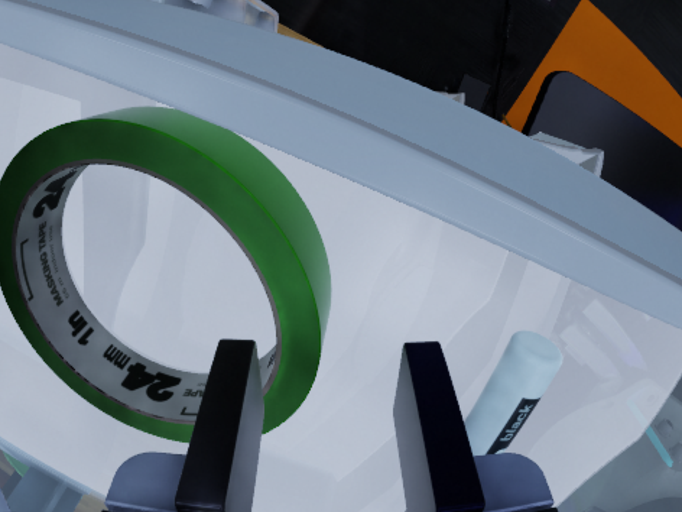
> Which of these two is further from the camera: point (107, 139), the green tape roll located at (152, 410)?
The green tape roll located at (152, 410).
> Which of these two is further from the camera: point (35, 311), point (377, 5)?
Point (377, 5).
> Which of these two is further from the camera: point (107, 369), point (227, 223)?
Point (107, 369).
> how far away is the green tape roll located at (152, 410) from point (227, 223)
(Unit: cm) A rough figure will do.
7 centimetres.
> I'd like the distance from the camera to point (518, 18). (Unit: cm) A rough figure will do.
87 centimetres.
